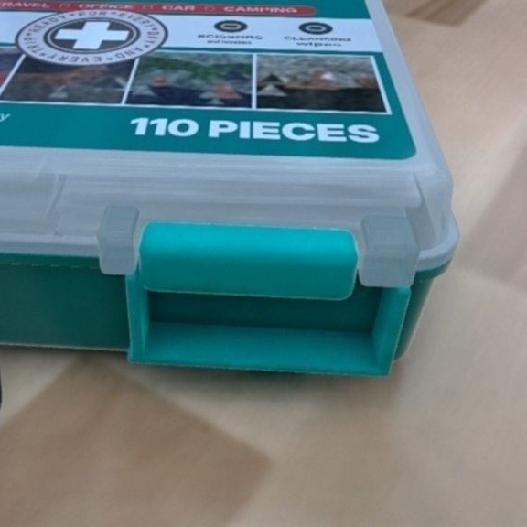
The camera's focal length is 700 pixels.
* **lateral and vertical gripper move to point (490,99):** 8.4 centimeters right, then 2.2 centimeters up
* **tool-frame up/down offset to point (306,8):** 5.2 centimeters up
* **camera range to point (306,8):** 17.5 centimeters
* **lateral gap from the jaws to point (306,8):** 1.3 centimeters right
